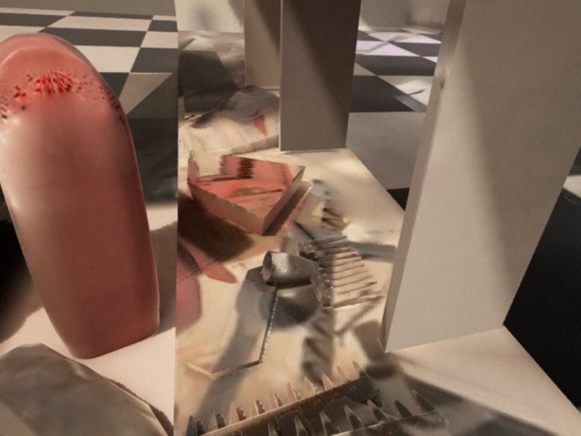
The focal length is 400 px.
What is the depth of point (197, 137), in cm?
61.8
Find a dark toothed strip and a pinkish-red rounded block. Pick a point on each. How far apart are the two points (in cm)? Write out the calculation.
Dark toothed strip: pixel (430, 428), depth ≈ 22.8 cm
Pinkish-red rounded block: pixel (81, 171), depth ≈ 28.5 cm
Offset in the image plane ≈ 27.9 cm
Depth offset = 28.5 - 22.8 = 5.7 cm
Distance = √(offset in the image plane² + depth offset²) = √(27.9² + 5.7²) = 28.5 cm
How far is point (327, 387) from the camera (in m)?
0.281
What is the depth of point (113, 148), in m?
0.291
